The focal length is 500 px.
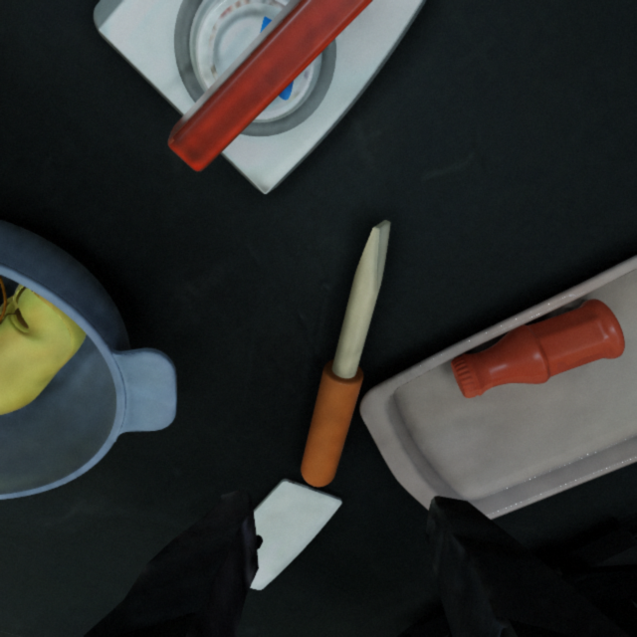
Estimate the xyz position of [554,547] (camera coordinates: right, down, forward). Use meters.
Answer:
(0.181, 0.176, 0.385)

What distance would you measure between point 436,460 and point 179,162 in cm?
22.2

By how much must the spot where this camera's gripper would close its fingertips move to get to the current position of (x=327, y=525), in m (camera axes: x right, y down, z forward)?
(0.002, 0.100, 0.239)

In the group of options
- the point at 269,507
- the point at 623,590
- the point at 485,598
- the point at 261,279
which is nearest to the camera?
the point at 485,598

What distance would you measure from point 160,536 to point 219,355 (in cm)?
15.2

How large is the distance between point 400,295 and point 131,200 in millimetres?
123

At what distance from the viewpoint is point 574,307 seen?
0.249 metres

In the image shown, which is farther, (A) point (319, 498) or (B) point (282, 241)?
(A) point (319, 498)

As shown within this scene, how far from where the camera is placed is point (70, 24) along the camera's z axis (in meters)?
0.162

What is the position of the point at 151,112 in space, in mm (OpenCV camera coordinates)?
(-59, -73, 180)

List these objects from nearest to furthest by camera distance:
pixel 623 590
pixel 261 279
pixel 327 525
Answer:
pixel 261 279
pixel 327 525
pixel 623 590

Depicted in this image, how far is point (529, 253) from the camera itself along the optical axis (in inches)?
9.09

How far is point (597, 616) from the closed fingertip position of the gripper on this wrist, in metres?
0.044

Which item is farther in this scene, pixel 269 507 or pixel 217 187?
pixel 269 507

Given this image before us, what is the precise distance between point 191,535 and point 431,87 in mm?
171

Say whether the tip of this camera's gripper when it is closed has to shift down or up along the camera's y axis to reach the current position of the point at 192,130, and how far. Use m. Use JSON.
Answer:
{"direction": "up", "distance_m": 0.079}

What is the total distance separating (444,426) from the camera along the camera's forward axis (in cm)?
28.7

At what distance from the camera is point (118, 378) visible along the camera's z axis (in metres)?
0.177

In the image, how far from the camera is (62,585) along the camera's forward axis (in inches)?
13.35

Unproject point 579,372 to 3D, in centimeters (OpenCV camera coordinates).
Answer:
(14.1, 2.9, 27.2)

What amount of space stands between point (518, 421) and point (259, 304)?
0.168 metres

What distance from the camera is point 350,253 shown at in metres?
0.221

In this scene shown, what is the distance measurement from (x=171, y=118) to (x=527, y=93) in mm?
133

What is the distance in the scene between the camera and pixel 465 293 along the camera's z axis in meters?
0.239

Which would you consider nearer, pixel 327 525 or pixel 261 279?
pixel 261 279

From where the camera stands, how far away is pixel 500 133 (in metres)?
0.198

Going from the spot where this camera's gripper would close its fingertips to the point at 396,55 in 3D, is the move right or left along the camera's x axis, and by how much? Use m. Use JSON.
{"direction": "right", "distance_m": 0.023}
